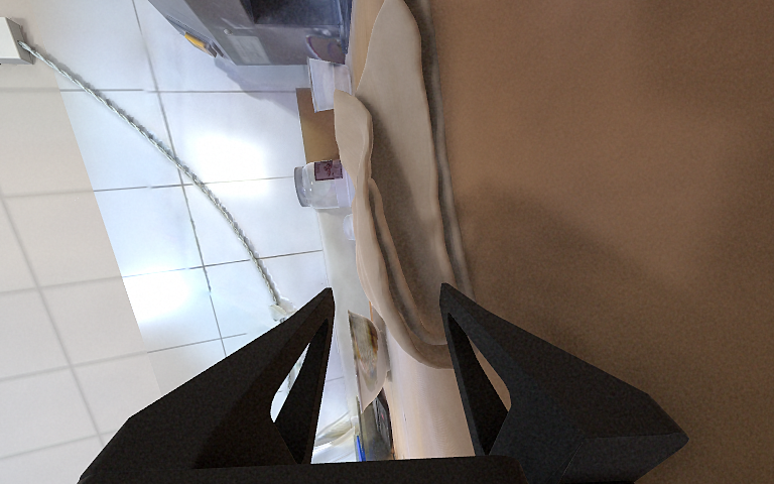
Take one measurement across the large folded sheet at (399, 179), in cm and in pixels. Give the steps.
True span ~ 23.8 cm
Endpoints: (375, 20), (428, 366)
Span in pixels = sqrt((428 - 375)**2 + (366 - 20)**2) = 350 px
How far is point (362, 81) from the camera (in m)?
0.23
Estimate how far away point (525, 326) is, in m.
0.10
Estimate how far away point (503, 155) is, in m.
0.10
